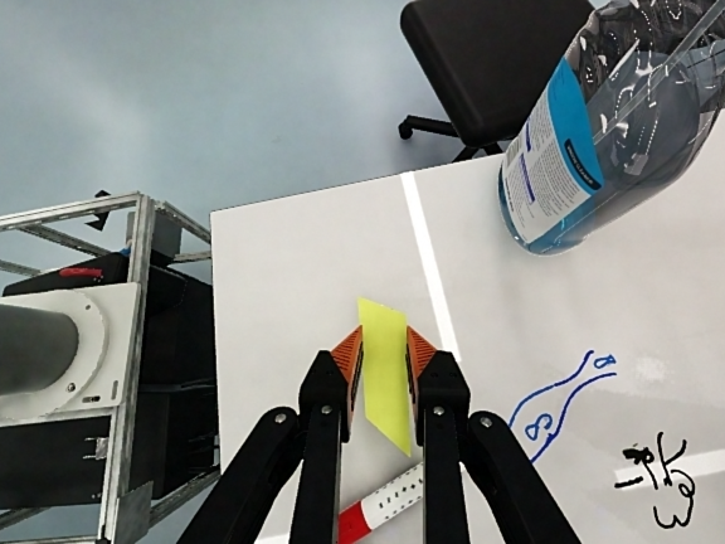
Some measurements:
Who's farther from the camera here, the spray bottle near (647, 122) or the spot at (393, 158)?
The spot at (393, 158)

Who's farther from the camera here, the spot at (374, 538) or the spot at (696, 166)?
The spot at (696, 166)

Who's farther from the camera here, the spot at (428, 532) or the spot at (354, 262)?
The spot at (354, 262)

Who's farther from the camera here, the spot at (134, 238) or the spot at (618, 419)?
The spot at (134, 238)

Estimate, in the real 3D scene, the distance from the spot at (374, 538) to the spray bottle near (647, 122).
30.1 cm

